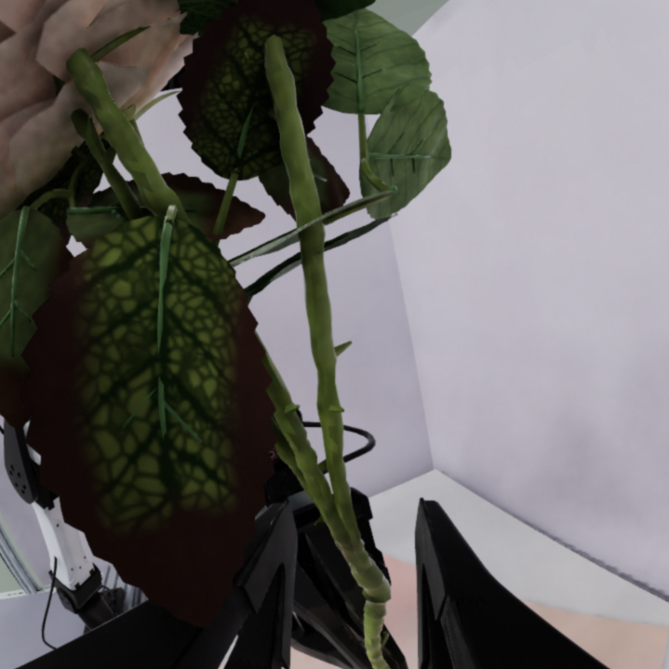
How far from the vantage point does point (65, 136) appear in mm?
38

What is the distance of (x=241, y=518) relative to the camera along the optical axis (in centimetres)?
3.3

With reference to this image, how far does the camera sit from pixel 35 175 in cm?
3.9

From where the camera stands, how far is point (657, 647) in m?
0.196

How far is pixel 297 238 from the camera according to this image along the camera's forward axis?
0.074 m

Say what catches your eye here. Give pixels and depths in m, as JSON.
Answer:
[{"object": "pale flower stem", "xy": [168, 415], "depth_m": 0.032}]

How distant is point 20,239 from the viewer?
36 millimetres

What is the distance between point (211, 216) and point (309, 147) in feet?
0.101

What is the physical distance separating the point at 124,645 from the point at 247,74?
72mm

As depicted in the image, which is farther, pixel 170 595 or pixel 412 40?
pixel 412 40

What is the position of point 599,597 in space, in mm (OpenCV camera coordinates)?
(359, 367, 321)

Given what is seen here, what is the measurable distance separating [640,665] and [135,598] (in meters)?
0.855

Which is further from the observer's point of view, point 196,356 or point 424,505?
point 424,505

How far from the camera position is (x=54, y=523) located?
1.111 feet

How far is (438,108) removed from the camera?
66mm

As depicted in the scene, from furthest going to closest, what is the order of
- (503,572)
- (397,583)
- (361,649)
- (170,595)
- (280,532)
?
(397,583) > (503,572) > (361,649) > (280,532) > (170,595)

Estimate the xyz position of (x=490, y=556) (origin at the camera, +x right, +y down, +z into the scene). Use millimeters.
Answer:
(252, 370, 494)

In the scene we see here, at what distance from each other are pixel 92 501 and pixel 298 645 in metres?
0.182
